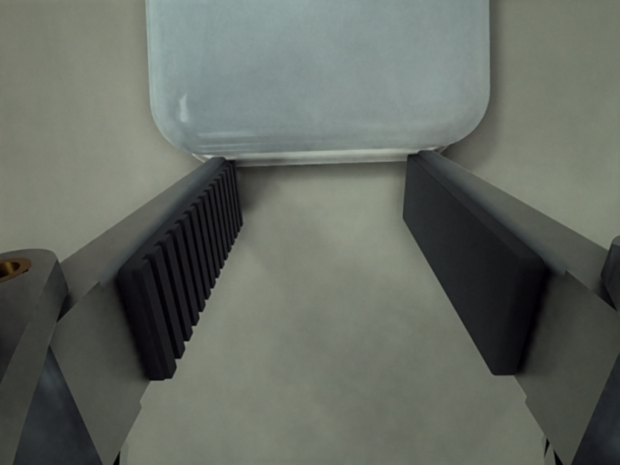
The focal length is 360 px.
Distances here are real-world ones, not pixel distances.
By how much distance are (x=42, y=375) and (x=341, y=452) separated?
10.6 cm

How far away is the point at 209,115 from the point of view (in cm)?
8.9

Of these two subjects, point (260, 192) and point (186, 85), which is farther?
point (260, 192)

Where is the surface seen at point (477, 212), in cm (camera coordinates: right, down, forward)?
(2.9, -0.3, 6.1)

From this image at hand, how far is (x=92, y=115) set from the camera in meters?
0.118

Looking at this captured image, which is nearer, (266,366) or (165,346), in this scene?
(165,346)

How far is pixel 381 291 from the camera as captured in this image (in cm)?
11.5

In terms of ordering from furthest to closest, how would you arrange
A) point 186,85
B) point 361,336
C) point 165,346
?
point 361,336
point 186,85
point 165,346

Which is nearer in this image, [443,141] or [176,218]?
[176,218]

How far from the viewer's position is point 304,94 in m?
0.088

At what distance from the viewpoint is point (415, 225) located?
9.6cm

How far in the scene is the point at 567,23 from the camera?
0.113 m

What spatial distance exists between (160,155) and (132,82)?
2.6cm

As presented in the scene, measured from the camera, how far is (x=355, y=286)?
11.6 centimetres

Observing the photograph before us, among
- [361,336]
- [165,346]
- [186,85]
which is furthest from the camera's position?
[361,336]

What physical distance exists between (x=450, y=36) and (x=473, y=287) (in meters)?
0.063

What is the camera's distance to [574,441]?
41 mm

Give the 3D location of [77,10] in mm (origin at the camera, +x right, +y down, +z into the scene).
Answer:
(-77, -73, 118)

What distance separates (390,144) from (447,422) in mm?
91

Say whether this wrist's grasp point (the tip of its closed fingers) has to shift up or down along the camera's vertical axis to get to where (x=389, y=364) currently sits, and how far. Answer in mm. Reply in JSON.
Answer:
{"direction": "down", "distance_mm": 57}

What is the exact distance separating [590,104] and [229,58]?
11.2 cm

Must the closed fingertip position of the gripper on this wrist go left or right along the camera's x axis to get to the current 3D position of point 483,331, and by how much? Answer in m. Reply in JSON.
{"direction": "right", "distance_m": 0.024}

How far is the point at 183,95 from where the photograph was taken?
0.089m

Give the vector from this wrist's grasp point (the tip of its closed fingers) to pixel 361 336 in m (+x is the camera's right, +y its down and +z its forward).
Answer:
(0.013, 0.048, 0.006)

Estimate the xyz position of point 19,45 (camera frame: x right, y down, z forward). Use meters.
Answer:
(-0.097, -0.062, 0.118)

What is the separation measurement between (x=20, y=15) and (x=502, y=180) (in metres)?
0.167

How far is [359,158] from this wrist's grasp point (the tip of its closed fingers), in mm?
15
